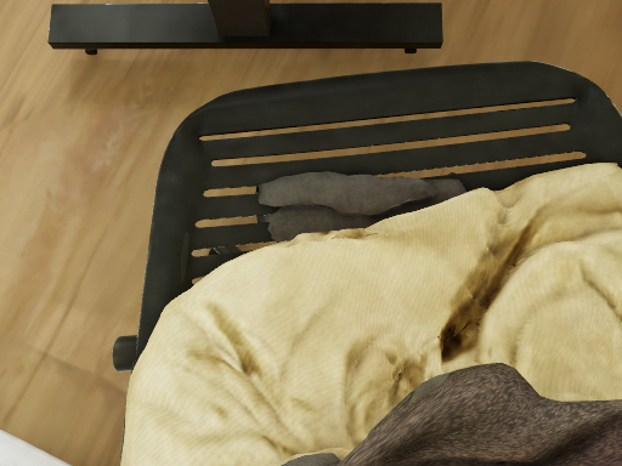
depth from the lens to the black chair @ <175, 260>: 53.9 centimetres.
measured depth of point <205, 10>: 104.1 centimetres.
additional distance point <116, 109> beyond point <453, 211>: 57.1 centimetres.
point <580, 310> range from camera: 48.7 centimetres.
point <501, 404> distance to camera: 35.3 centimetres.
